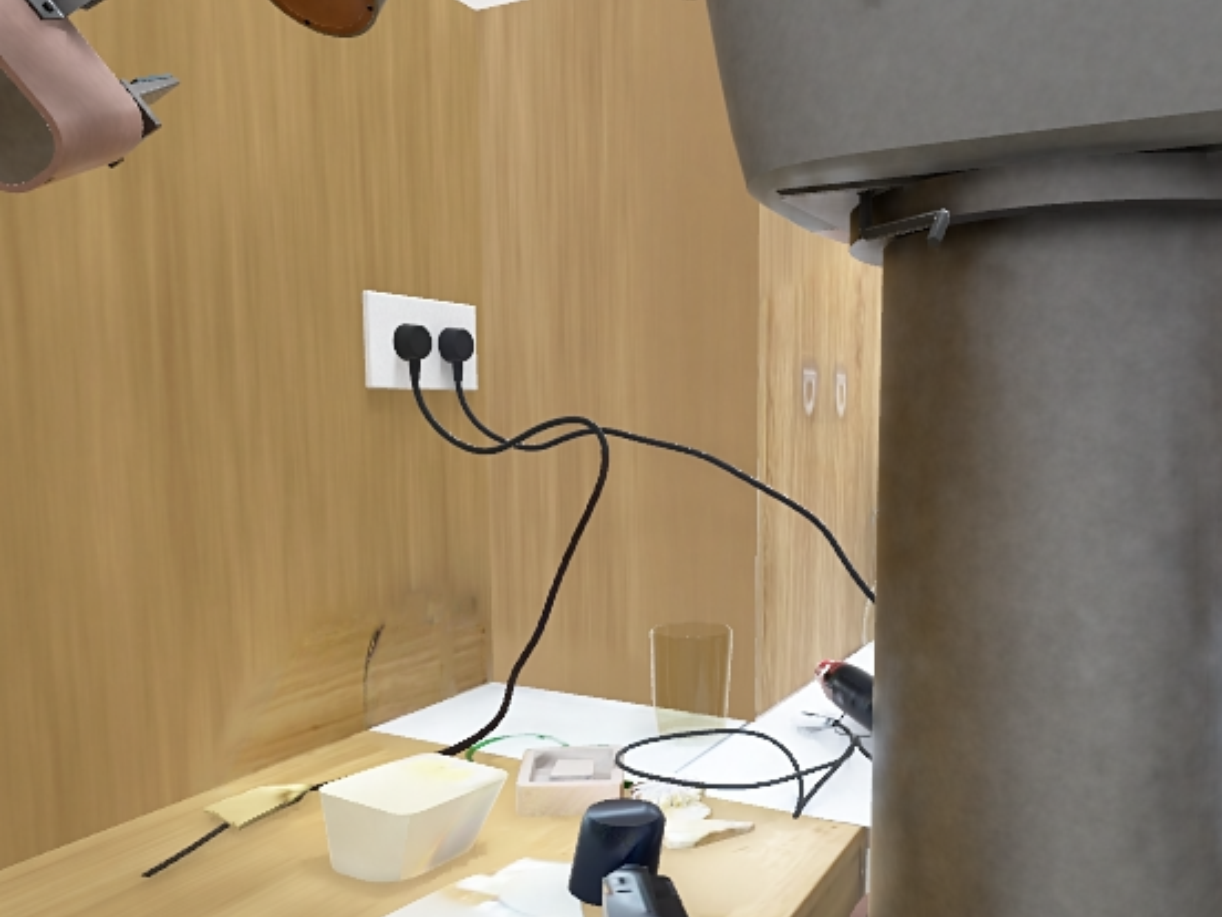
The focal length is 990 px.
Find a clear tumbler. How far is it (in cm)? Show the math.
Location: (696, 654)
Opposite edges: (650, 677), (729, 677)
Size in pixels = 729 - 650 = 79 px
Real size ≈ 7.1 cm
Distance from the camera = focal length · real size / size in pixels = 990 · 7.1 / 79 = 89.0 cm
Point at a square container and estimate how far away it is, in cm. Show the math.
Location: (567, 785)
Opposite edges: (516, 783), (623, 778)
Size in pixels = √((623 - 516)² + (783 - 778)²) = 107 px
Real size ≈ 8.0 cm
Distance from the camera = focal length · real size / size in pixels = 990 · 8.0 / 107 = 74.0 cm
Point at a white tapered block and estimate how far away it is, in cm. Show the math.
Location: (373, 845)
Opposite edges: (327, 842), (500, 790)
Size in pixels = √((500 - 327)² + (842 - 790)²) = 181 px
Real size ≈ 11.2 cm
Distance from the camera = focal length · real size / size in pixels = 990 · 11.2 / 181 = 61.3 cm
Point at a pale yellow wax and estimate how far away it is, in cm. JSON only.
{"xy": [275, 796], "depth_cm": 73.5}
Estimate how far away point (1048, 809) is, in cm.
35.5
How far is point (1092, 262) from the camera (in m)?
0.330
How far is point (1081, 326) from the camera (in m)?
0.333
